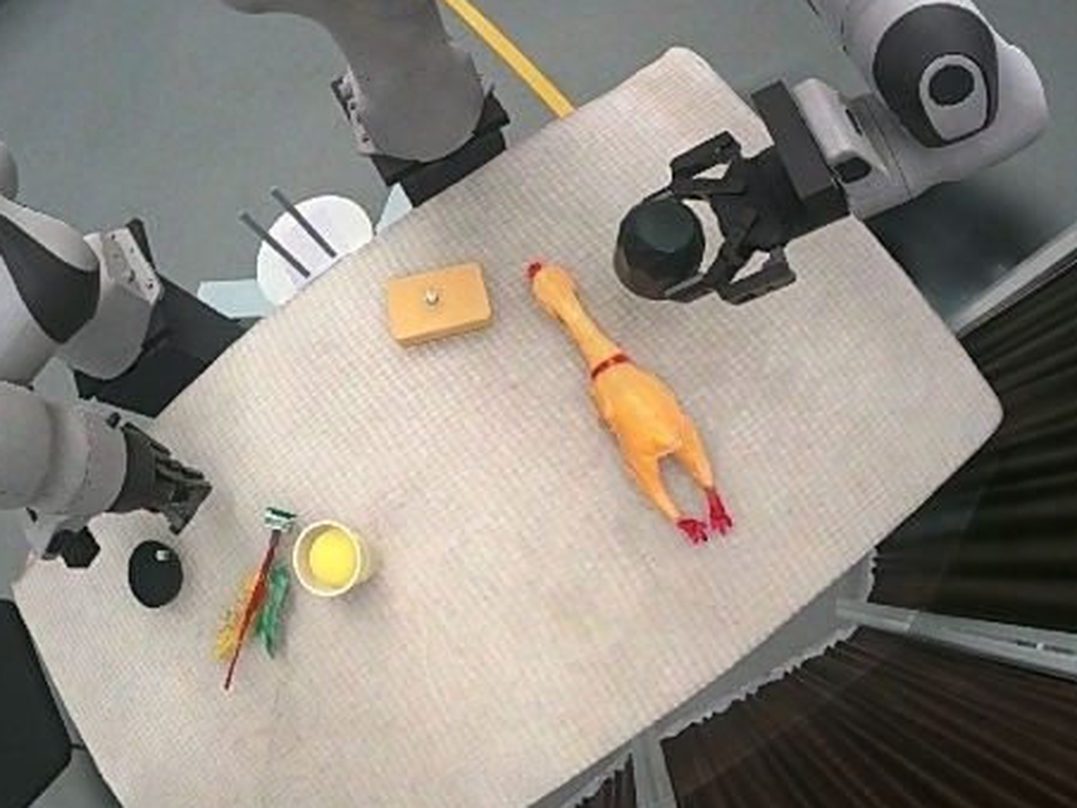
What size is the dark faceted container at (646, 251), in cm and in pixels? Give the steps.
Real span ≈ 6.9 cm
Edge pixels: (617, 238), (702, 259)
Span in pixels = √((702 − 617)² + (259 − 238)²) = 88 px
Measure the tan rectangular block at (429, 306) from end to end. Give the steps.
Real span ≈ 10.5 cm
Edge pixels: (391, 315), (486, 293)
Span in pixels = √((486 − 391)² + (315 − 293)²) = 98 px
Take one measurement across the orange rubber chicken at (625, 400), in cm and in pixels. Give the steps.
Real span ≈ 7.1 cm
Edge pixels: (600, 414), (661, 381)
Span in pixels = √((661 − 600)² + (414 − 381)²) = 69 px
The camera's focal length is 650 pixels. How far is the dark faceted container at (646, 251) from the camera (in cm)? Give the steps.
Distance = focal length × real span ÷ span in pixels = 650 × 6.9 ÷ 88 = 51.0 cm
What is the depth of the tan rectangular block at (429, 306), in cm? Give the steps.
Distance = focal length × real span ÷ span in pixels = 650 × 10.5 ÷ 98 = 69.6 cm
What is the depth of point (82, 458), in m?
0.382
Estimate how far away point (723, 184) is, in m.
0.467
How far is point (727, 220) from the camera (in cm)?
47.4
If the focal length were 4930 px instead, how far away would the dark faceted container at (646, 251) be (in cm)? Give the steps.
Distance = focal length × real span ÷ span in pixels = 4930 × 6.9 ÷ 88 = 386.6 cm
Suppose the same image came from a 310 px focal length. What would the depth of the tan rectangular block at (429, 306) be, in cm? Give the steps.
Distance = focal length × real span ÷ span in pixels = 310 × 10.5 ÷ 98 = 33.2 cm
